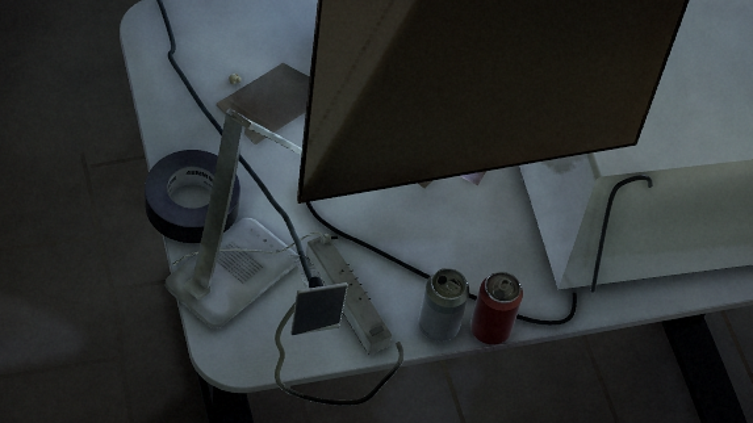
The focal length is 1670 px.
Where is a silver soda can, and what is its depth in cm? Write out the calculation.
Position in the image: (443, 310)
Edge pixels: (423, 299), (464, 310)
Size in pixels = sqrt((464 - 423)^2 + (310 - 299)^2) = 42 px
Real size: about 6.5 cm
Depth = focal length * real size / size in pixels = 1670 * 6.5 / 42 = 258.5 cm
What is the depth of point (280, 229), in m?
2.68
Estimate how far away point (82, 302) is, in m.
3.45
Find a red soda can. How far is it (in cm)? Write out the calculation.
Position in the image: (486, 317)
Edge pixels: (475, 301), (517, 315)
Size in pixels = sqrt((517 - 475)^2 + (315 - 301)^2) = 44 px
Real size: about 6.8 cm
Depth = focal length * real size / size in pixels = 1670 * 6.8 / 44 = 258.1 cm
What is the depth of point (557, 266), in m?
2.62
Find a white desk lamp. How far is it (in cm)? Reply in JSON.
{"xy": [220, 293], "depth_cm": 259.1}
